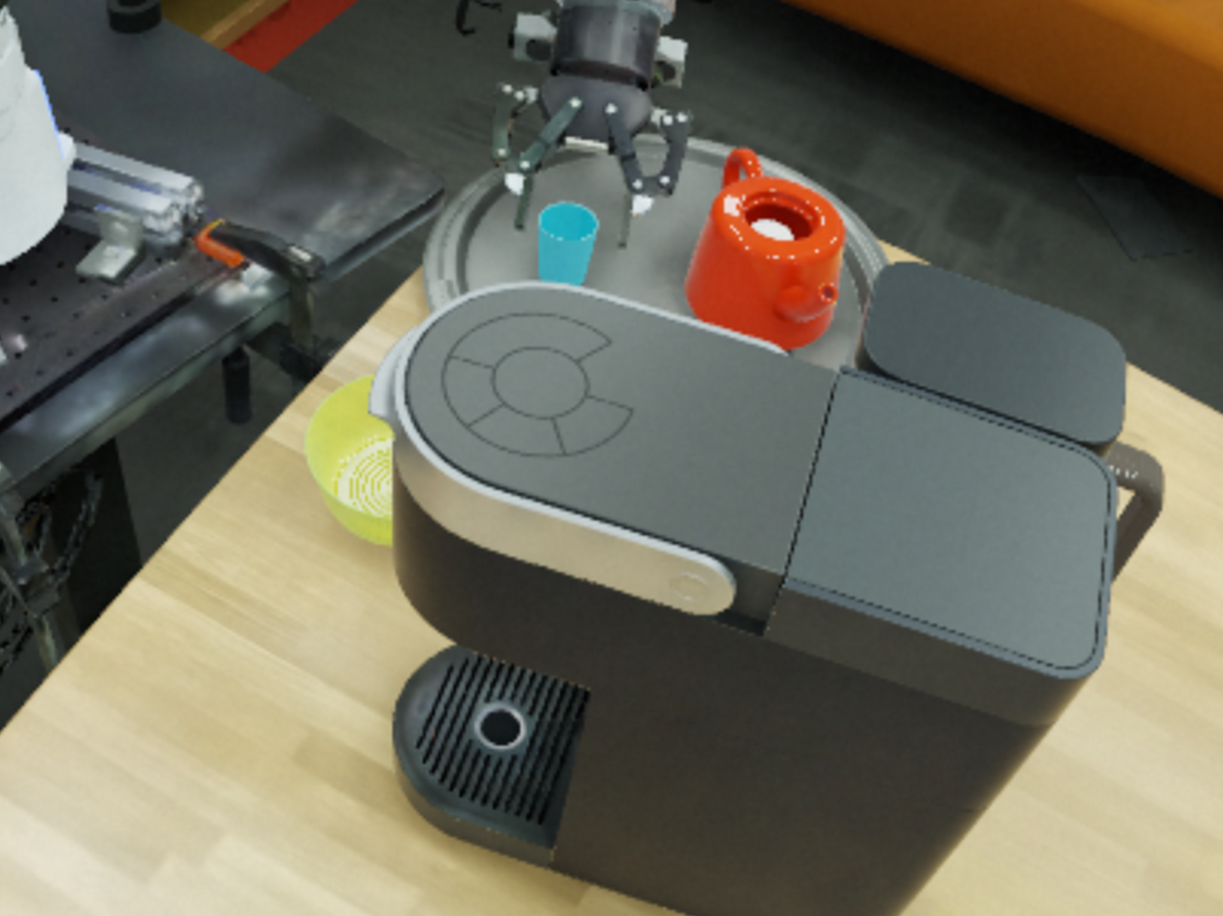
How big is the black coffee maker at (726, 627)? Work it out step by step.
True size ≈ 27.4 cm
Edge pixels: (392, 519), (1049, 732)
Apparent size = √((1049 - 392)² + (732 - 519)²) = 691 px
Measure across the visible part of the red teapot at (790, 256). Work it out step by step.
True size ≈ 9.9 cm
Edge pixels: (703, 228), (839, 273)
Apparent size = √((839 - 703)² + (273 - 228)²) = 143 px
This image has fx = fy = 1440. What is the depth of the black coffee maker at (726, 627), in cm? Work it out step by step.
Depth = focal length × true size / apparent size = 1440 × 27.4 / 691 = 57.1 cm
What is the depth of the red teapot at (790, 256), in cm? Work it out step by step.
Depth = focal length × true size / apparent size = 1440 × 9.9 / 143 = 99.7 cm
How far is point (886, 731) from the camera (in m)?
0.560
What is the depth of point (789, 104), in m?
2.323
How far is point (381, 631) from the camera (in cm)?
85.5
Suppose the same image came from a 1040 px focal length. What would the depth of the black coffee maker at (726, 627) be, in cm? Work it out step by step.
Depth = focal length × true size / apparent size = 1040 × 27.4 / 691 = 41.2 cm
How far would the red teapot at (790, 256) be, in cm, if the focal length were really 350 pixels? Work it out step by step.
Depth = focal length × true size / apparent size = 350 × 9.9 / 143 = 24.2 cm
